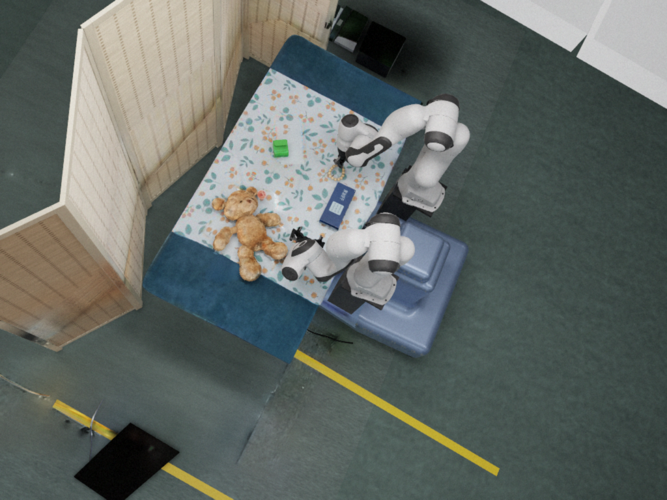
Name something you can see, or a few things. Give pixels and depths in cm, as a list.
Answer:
- brown teddy bear [241, 210]: 286.4 cm
- black mat [124, 454]: 330.1 cm

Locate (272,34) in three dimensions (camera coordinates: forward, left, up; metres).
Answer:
(3.576, 0.325, 1.149)

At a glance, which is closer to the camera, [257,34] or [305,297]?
[305,297]

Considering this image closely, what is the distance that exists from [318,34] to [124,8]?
1.430 metres

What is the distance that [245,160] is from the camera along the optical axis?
302.5cm

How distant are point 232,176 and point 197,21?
72.1 cm

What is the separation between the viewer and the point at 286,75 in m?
3.161

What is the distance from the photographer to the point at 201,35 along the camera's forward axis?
2.616m

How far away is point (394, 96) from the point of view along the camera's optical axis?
3.217m

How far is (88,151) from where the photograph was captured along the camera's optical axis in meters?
2.167

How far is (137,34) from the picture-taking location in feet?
7.438

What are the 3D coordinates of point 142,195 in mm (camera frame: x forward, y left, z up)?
(3424, 974, 278)

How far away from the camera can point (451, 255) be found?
3529mm

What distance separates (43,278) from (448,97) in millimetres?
1575

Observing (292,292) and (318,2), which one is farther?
(318,2)

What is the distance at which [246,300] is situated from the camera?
2.871 m

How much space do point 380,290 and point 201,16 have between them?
4.291 feet

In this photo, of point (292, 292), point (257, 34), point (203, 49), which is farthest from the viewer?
point (257, 34)
